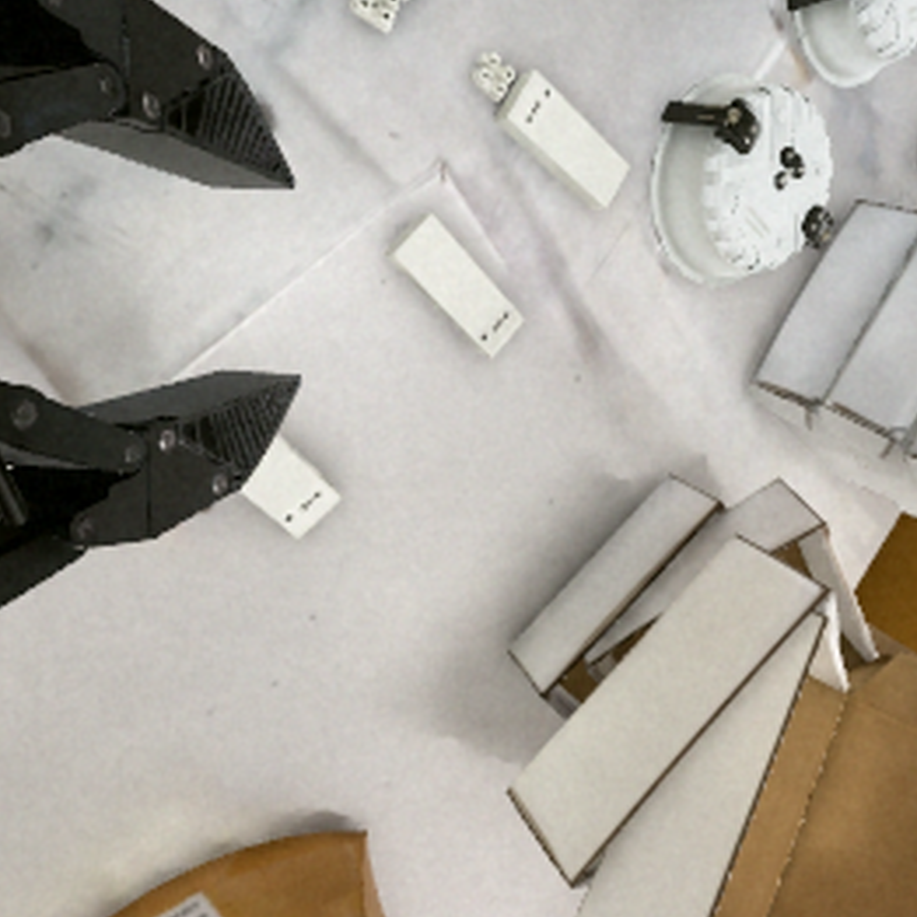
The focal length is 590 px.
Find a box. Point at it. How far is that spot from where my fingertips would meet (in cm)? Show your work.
Where the fingertips would meet: pixel (263, 281), depth ≈ 19.2 cm
Box: pixel (743, 579), depth ≈ 35.2 cm
Ahead = object depth − fingertip depth = 35.2 − 19.2 = 16.0 cm
Right of the fingertips ≈ 22.1 cm
Down from the fingertips ≈ 15.1 cm
Total distance = √(ahead² + right² + down²) = √(16.0² + 22.1² + 15.1²) = 31.2 cm
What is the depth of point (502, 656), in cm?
48.4
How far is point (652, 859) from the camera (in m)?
0.302
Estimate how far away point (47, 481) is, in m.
0.114
